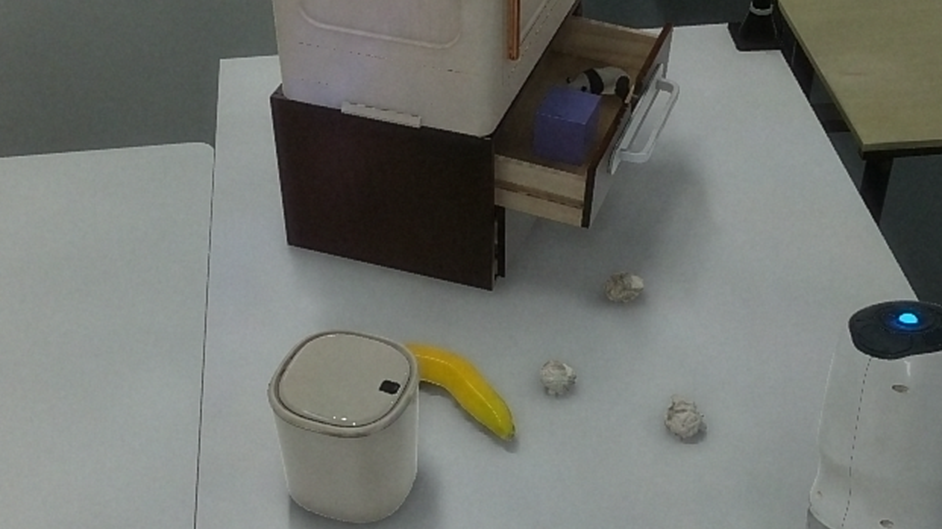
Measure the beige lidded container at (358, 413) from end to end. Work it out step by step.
True span ≈ 18.2 cm
Edge pixels: (339, 519), (345, 329)
Apparent span = sqrt((345 - 339)^2 + (519 - 329)^2) = 190 px
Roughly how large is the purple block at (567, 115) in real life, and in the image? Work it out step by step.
True span ≈ 8.3 cm
Edge pixels: (557, 160), (574, 89)
Apparent span = sqrt((574 - 557)^2 + (160 - 89)^2) = 73 px
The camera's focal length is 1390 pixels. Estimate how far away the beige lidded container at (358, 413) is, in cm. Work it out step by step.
Depth = focal length * true span / apparent span = 1390 * 18.2 / 190 = 133.1 cm
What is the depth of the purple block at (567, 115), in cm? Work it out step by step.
Depth = focal length * true span / apparent span = 1390 * 8.3 / 73 = 158.0 cm
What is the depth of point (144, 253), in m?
1.663
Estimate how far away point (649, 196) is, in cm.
172.3
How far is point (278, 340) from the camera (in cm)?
153.3
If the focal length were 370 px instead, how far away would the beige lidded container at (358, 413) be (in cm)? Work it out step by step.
Depth = focal length * true span / apparent span = 370 * 18.2 / 190 = 35.4 cm
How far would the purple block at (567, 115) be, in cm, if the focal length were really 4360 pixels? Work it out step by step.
Depth = focal length * true span / apparent span = 4360 * 8.3 / 73 = 495.7 cm
